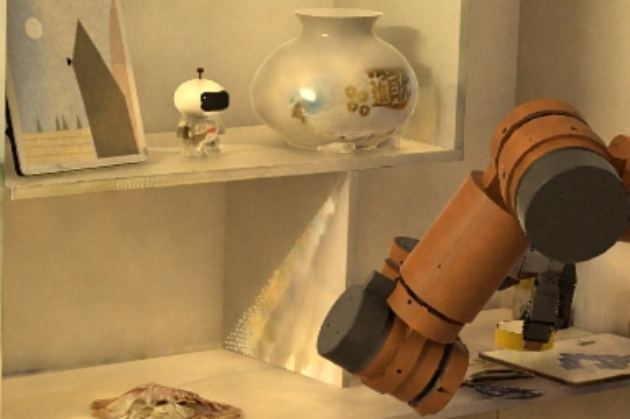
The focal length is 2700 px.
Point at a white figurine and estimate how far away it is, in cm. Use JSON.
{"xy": [196, 132], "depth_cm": 346.7}
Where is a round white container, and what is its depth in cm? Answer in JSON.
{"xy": [333, 109], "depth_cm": 352.6}
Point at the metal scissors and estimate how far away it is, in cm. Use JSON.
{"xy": [484, 390], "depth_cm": 362.2}
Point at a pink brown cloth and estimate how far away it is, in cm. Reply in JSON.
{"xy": [204, 416], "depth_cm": 340.0}
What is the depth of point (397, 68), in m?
3.582
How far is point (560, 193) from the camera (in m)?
2.961
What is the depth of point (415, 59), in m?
3.704
